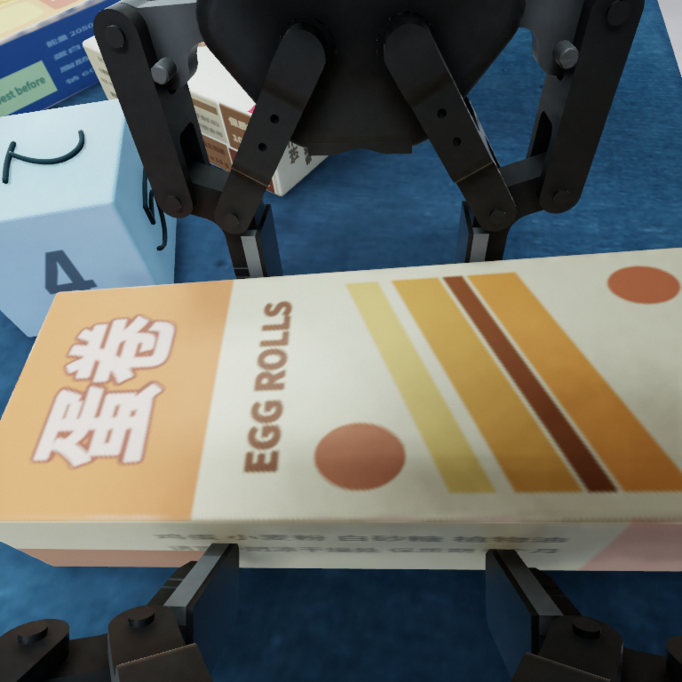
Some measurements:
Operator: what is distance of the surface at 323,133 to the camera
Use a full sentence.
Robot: Along the camera's viewing axis, the surface at 323,133 is 144 millimeters out.
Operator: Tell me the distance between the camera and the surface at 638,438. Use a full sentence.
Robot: From where the picture was taken, the surface at 638,438 is about 124 millimeters away.
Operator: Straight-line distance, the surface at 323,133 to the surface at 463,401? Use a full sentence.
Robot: The surface at 463,401 lies at a distance from the surface at 323,133 of about 87 millimeters.
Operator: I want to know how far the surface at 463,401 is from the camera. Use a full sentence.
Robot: In camera coordinates, the surface at 463,401 has a depth of 137 millimeters.
